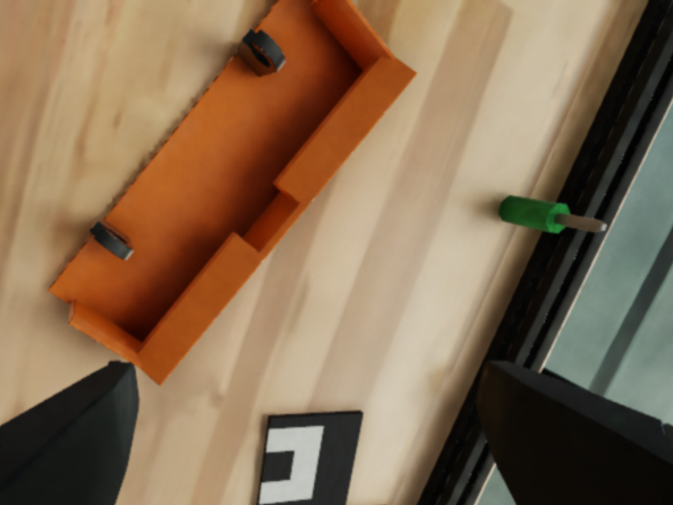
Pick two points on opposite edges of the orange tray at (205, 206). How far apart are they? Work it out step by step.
True span ≈ 15.5 cm
Endpoints: (96, 339), (362, 15)
Span in pixels = √((362 − 96)² + (339 − 15)²) = 419 px
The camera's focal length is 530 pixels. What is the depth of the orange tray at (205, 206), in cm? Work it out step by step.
Distance = focal length × true span / span in pixels = 530 × 15.5 / 419 = 19.6 cm
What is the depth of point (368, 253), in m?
0.250
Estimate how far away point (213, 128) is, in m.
0.207
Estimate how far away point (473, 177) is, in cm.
25.4
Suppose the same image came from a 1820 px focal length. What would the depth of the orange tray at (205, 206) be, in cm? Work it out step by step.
Distance = focal length × true span / span in pixels = 1820 × 15.5 / 419 = 67.3 cm
